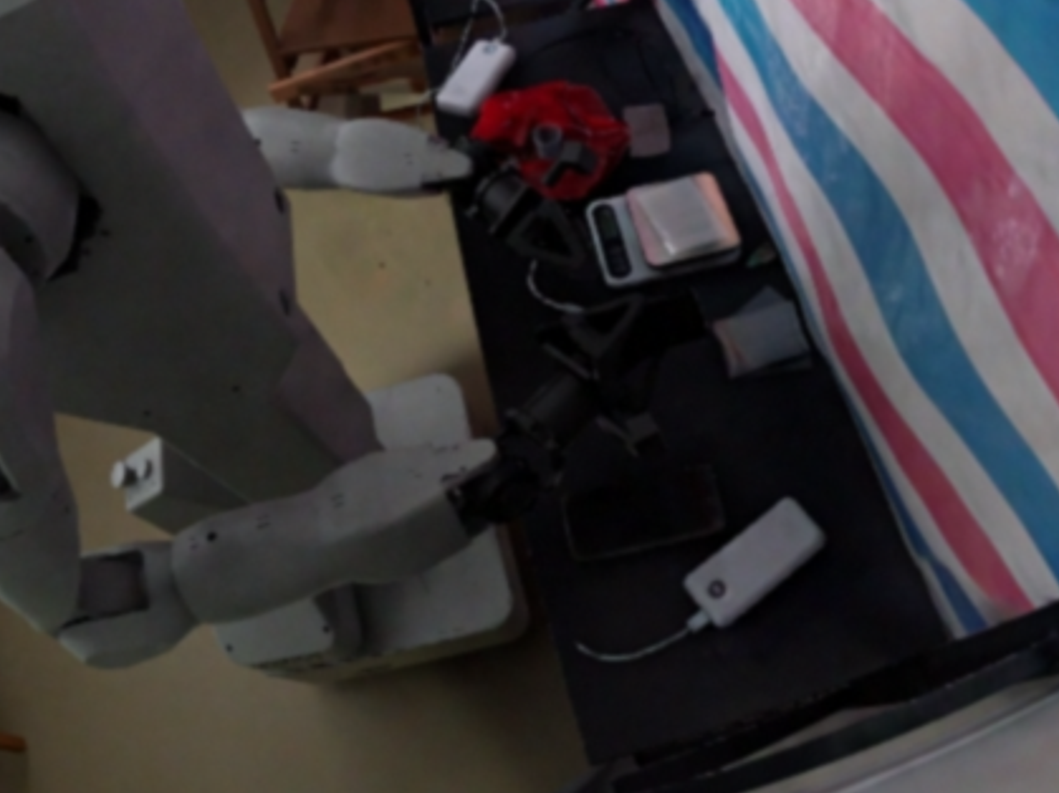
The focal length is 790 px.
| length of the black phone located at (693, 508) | 0.171 m |
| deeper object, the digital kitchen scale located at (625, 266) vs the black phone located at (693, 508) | The digital kitchen scale |
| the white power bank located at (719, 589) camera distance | 0.764 m |
